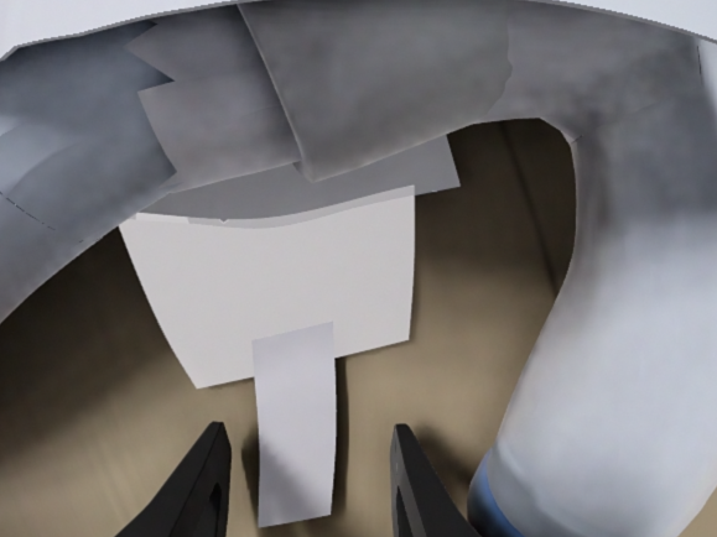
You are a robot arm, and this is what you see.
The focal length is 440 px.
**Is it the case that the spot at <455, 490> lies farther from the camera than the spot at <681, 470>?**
Yes.

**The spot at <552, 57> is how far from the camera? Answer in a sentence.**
The spot at <552, 57> has a depth from the camera of 0.057 metres.

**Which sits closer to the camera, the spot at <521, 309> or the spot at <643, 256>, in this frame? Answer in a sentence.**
The nearer to the camera, of the spot at <521, 309> and the spot at <643, 256>, is the spot at <643, 256>.

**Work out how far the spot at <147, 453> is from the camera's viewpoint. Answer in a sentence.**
Measured from the camera, the spot at <147, 453> is 0.112 metres away.

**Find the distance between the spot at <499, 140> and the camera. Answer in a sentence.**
Along the camera's viewing axis, the spot at <499, 140> is 0.124 metres out.

